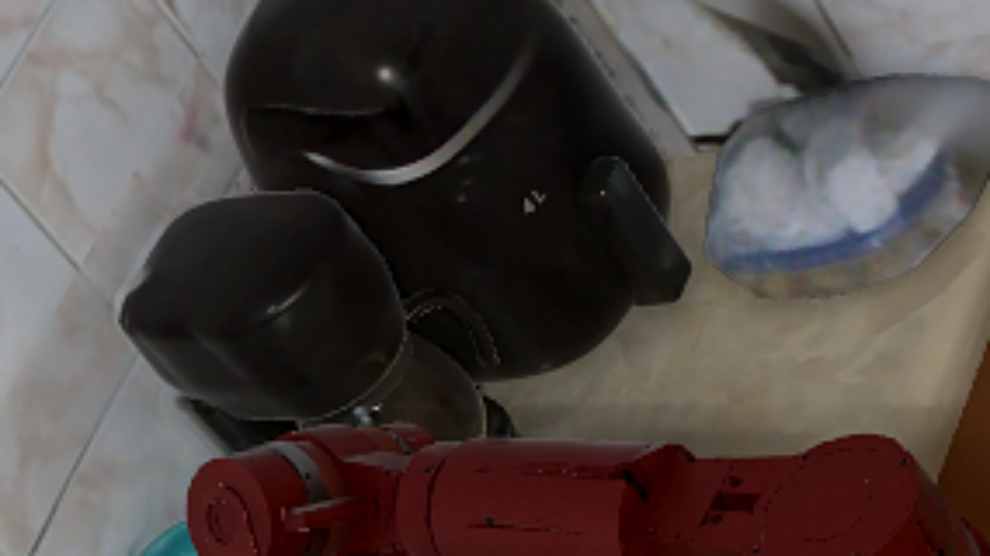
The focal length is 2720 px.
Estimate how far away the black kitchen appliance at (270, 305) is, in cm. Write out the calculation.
Real size ~ 17.3 cm
Opposite edges: (161, 378), (367, 241)
Size in the image = sqrt((367 - 161)**2 + (378 - 241)**2) = 247 px
Distance from the camera = focal length * real size / size in the image = 2720 * 17.3 / 247 = 190.5 cm
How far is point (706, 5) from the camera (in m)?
1.873
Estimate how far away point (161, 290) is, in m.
1.814
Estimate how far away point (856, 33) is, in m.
1.838
